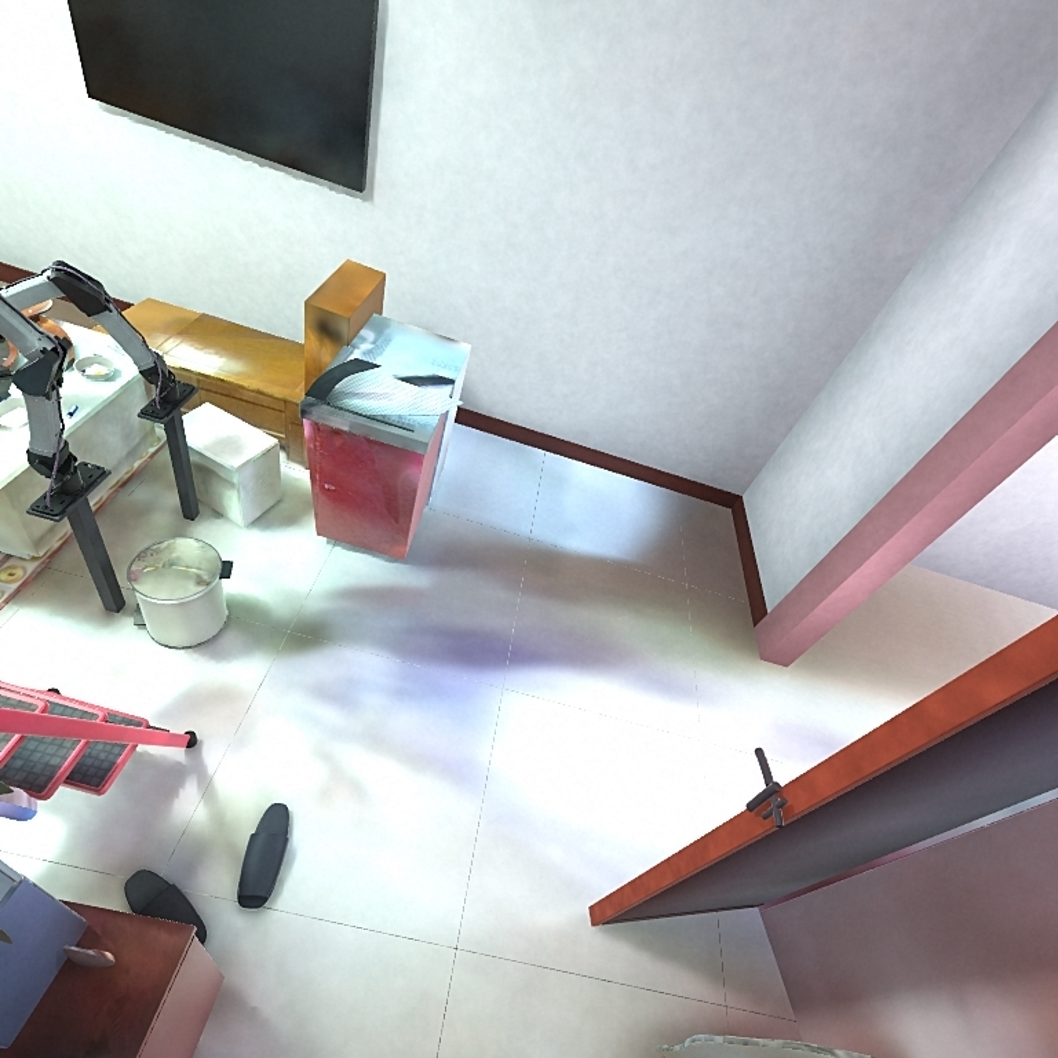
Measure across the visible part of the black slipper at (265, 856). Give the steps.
True span ≈ 10.5 cm
Edge pixels: (245, 851), (283, 862)
Span in the image = √((283 - 245)² + (862 - 851)²) = 40 px
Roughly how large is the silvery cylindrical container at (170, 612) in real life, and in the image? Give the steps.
True span ≈ 37.2 cm
Edge pixels: (170, 648), (183, 537)
Span in the image = √((183 - 170)² + (648 - 537)²) = 112 px
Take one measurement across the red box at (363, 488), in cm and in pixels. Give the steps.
True span ≈ 48.6 cm
Edge pixels: (311, 491), (430, 485)
Span in the image = √((430 - 311)² + (491 - 485)²) = 119 px
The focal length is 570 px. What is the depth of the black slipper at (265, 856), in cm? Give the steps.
Depth = focal length × true span / span in the image = 570 × 10.5 / 40 = 149.6 cm
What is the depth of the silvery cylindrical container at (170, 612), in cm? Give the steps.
Depth = focal length × true span / span in the image = 570 × 37.2 / 112 = 189.3 cm
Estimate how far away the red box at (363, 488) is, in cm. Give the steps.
Depth = focal length × true span / span in the image = 570 × 48.6 / 119 = 232.8 cm
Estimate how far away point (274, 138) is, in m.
2.28
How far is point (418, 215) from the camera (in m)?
2.45
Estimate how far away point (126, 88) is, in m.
2.22
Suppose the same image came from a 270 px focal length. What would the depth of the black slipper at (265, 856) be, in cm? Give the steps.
Depth = focal length × true span / span in the image = 270 × 10.5 / 40 = 70.9 cm
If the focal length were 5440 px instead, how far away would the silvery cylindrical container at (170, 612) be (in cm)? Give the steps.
Depth = focal length × true span / span in the image = 5440 × 37.2 / 112 = 1806.9 cm
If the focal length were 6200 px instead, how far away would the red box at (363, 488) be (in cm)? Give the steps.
Depth = focal length × true span / span in the image = 6200 × 48.6 / 119 = 2532.1 cm
